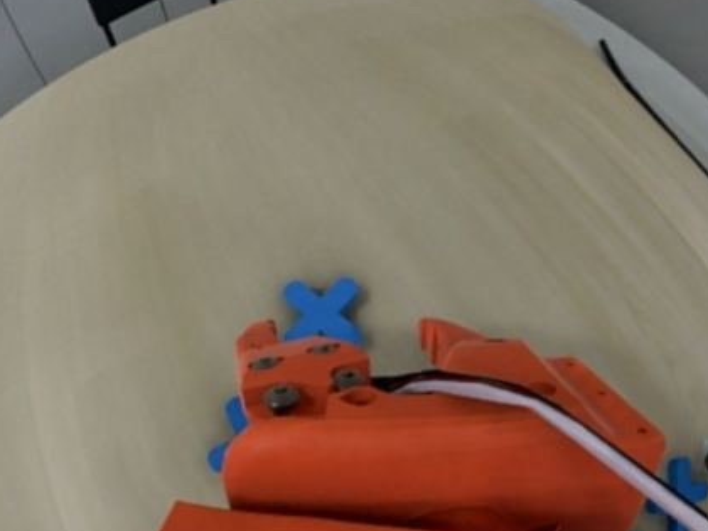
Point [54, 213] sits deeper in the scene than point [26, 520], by one hundred six millimetres.
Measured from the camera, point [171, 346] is one hundred eighty millimetres away.
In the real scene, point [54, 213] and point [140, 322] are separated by one hundred forty-five millimetres, point to point.
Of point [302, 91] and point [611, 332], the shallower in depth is point [611, 332].
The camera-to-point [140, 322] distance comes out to one hundred eighty-seven millimetres.
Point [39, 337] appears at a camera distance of one hundred eighty-two millimetres.
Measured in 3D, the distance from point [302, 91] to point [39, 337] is two hundred sixty-four millimetres.
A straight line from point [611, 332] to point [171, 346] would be two hundred forty-one millimetres long.
